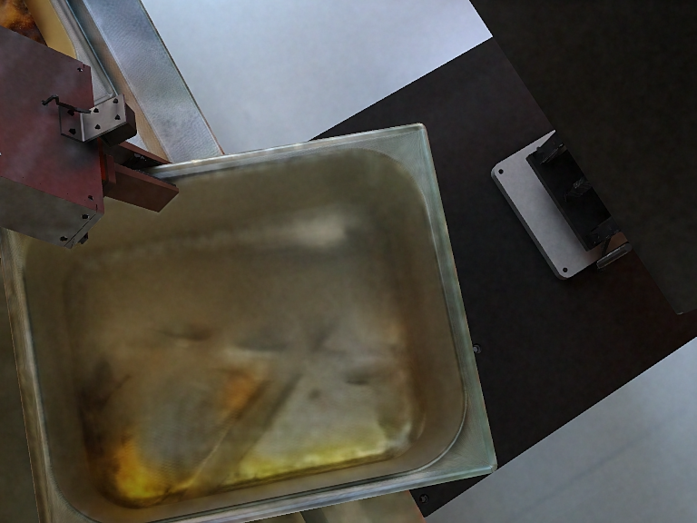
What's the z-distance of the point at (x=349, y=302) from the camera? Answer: About 1046 millimeters.
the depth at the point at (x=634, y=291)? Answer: Its depth is about 1554 millimeters.
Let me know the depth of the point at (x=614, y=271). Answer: 1556 millimeters, roughly.
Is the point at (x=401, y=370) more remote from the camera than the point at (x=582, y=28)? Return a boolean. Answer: True
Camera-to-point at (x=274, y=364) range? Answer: I'd say 1030 millimeters.
